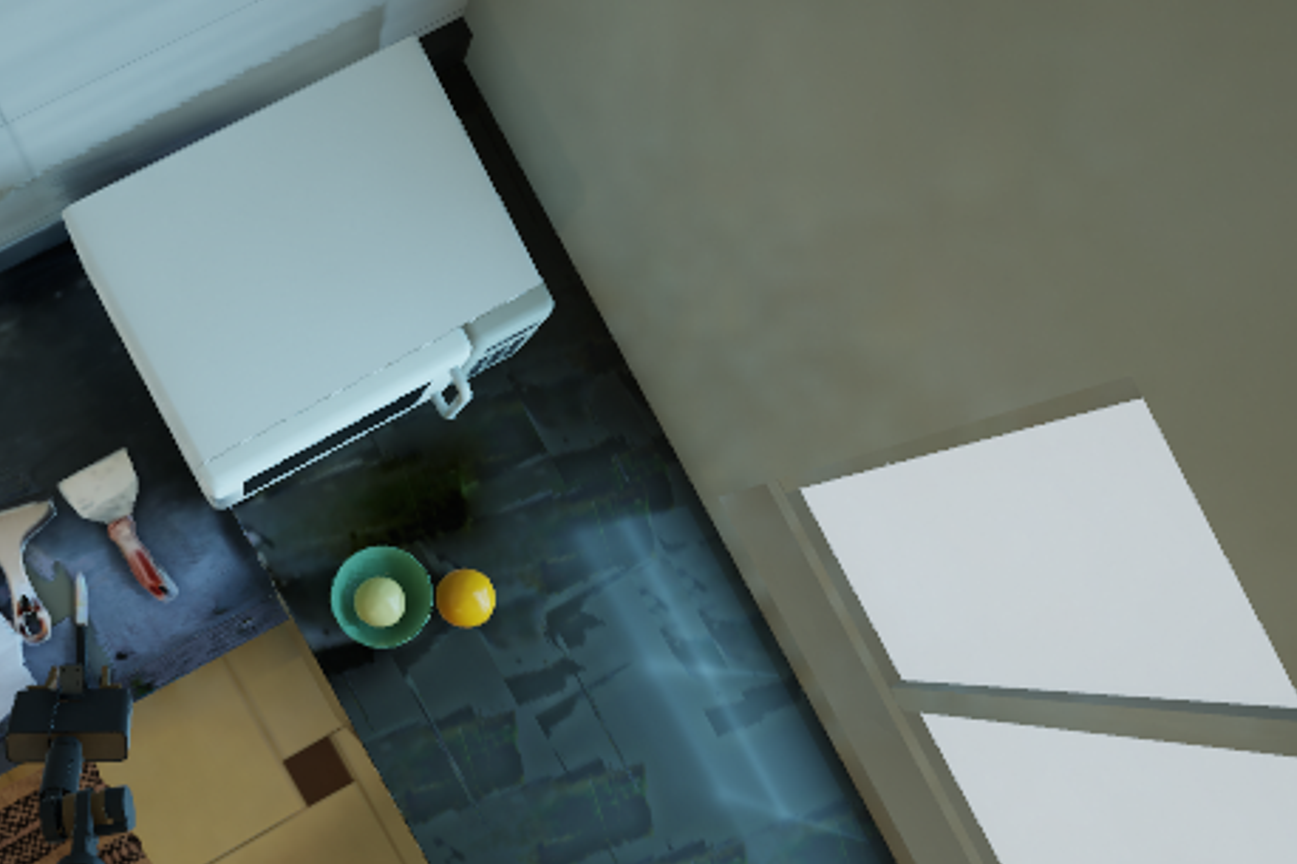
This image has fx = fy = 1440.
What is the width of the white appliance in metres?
0.46

